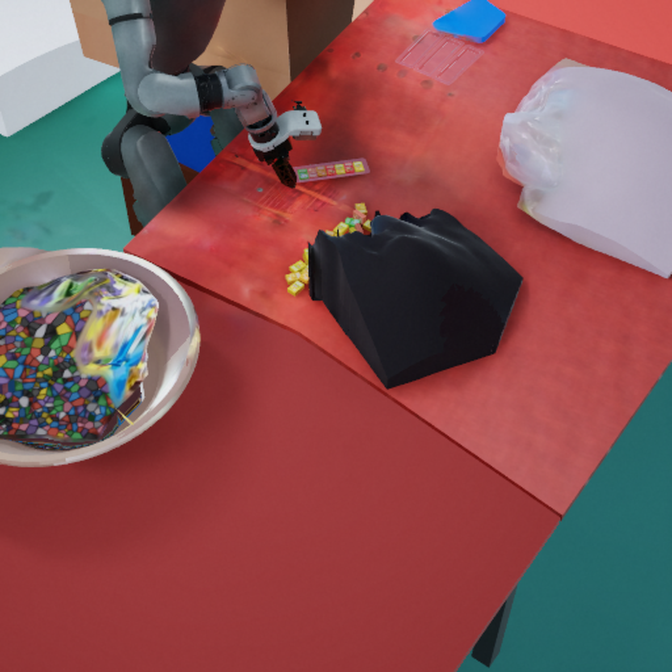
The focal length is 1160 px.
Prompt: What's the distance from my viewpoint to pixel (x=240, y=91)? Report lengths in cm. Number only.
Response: 182

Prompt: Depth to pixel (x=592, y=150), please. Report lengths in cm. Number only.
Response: 203

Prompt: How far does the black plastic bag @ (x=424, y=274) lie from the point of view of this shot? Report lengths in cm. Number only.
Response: 176

